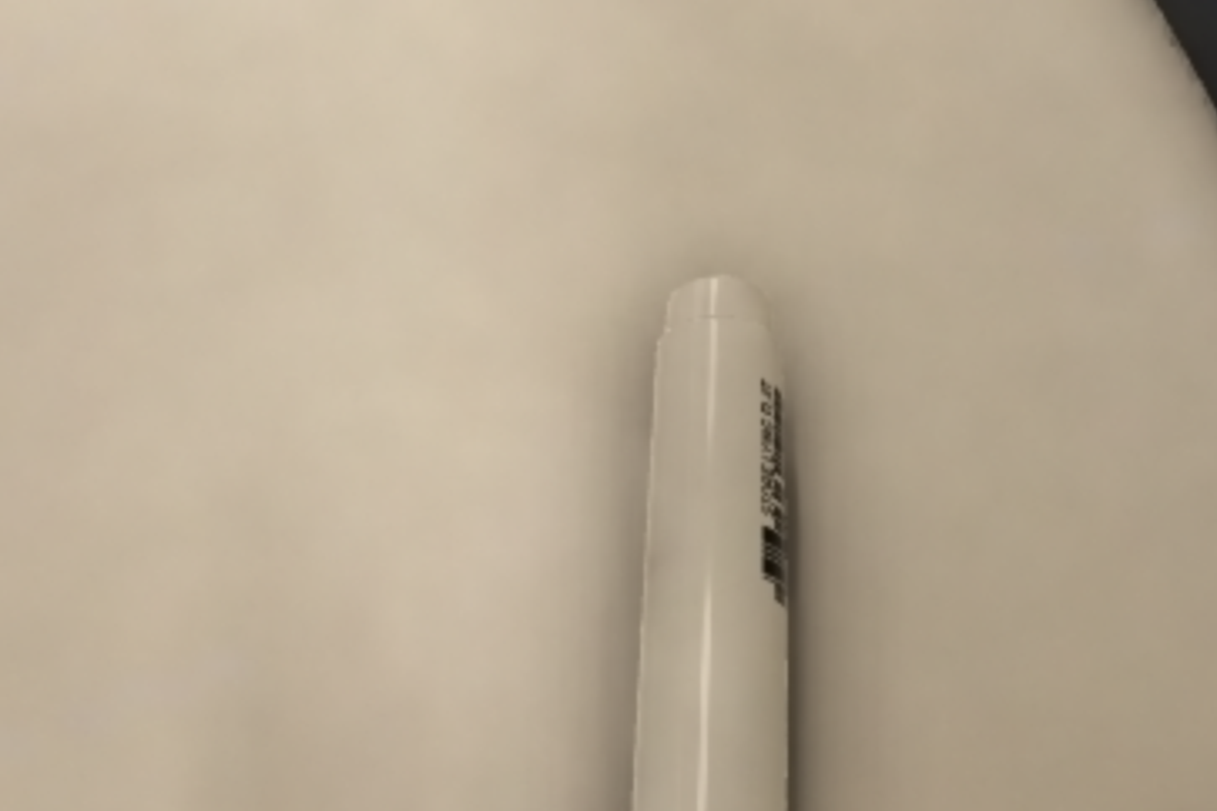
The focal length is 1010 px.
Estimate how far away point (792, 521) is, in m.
0.117
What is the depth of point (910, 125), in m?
0.146
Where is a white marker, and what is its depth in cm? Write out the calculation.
Position in the image: (699, 792)
Edge pixels: (637, 722), (787, 726)
Apparent size = √((787 - 637)² + (726 - 722)²) = 150 px
Real size ≈ 1.4 cm
Distance = focal length · real size / apparent size = 1010 · 1.4 / 150 = 9.4 cm
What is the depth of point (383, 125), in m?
0.146
